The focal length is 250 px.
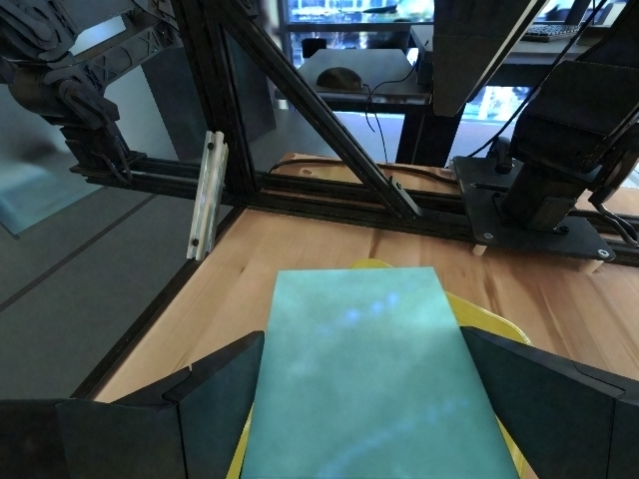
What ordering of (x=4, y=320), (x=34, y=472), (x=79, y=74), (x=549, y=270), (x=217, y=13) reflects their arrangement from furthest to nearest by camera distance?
(x=4, y=320)
(x=79, y=74)
(x=549, y=270)
(x=217, y=13)
(x=34, y=472)

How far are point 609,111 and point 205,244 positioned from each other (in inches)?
14.89

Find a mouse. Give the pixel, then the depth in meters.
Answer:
(329, 75), 0.582 meters

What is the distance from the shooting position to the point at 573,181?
0.239 metres

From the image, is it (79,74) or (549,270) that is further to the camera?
(79,74)

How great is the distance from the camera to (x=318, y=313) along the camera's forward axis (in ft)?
0.344

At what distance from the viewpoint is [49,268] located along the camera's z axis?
1373 millimetres

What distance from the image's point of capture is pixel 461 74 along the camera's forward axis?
0.117 meters

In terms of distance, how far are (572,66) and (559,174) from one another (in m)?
0.092

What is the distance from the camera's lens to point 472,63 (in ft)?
0.365

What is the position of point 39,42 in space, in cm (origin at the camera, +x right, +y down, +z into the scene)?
(-32.4, -22.8, 29.4)

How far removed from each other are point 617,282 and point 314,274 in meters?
0.342

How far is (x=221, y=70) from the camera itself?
0.253 m

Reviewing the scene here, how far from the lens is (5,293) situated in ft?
4.132

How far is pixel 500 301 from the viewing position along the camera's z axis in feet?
0.816

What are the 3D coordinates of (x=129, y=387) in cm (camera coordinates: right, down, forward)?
(-14.8, 11.5, 19.8)

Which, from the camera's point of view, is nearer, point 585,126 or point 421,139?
point 585,126

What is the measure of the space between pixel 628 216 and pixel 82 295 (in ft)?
5.980
